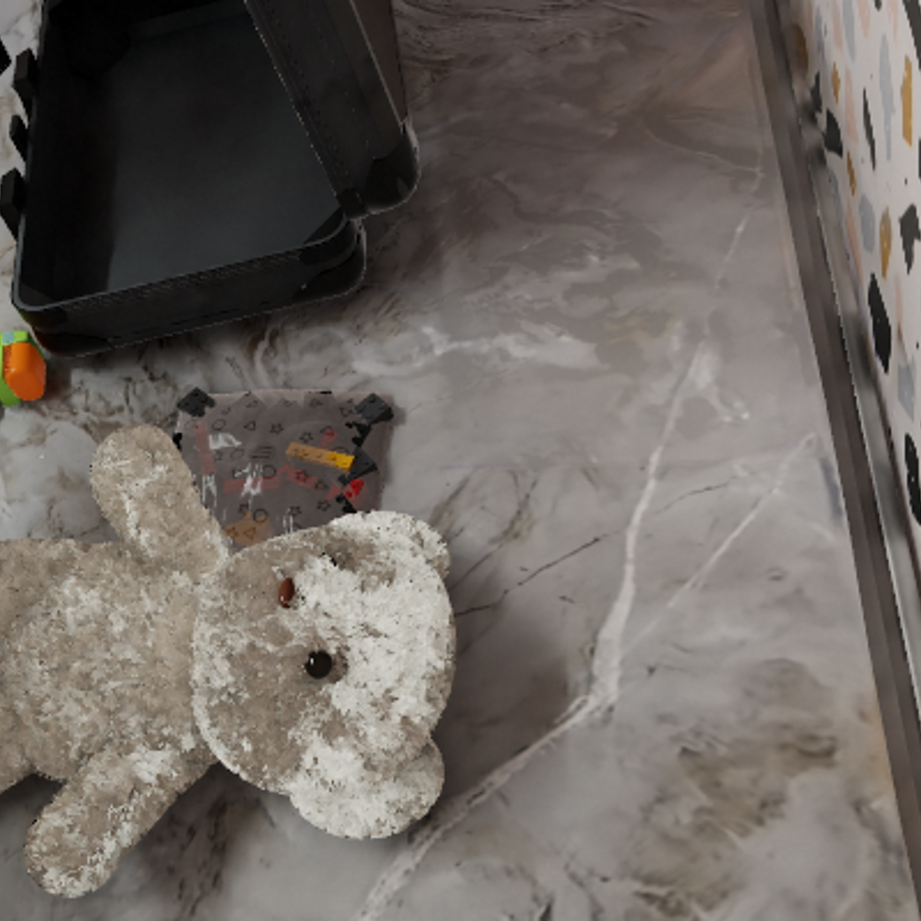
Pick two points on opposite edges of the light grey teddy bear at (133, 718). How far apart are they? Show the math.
True size ≈ 20.0 cm
Edge pixels: (106, 879), (179, 453)
Size in the image = √((179 - 106)² + (879 - 453)²) = 432 px
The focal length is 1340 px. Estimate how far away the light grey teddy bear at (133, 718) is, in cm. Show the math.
Depth = focal length · true size / size in the image = 1340 · 20.0 / 432 = 62.0 cm
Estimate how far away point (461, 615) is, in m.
0.675
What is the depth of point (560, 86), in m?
0.896
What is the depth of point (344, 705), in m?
0.575
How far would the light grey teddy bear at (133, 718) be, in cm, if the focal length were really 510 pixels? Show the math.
Depth = focal length · true size / size in the image = 510 · 20.0 / 432 = 23.6 cm
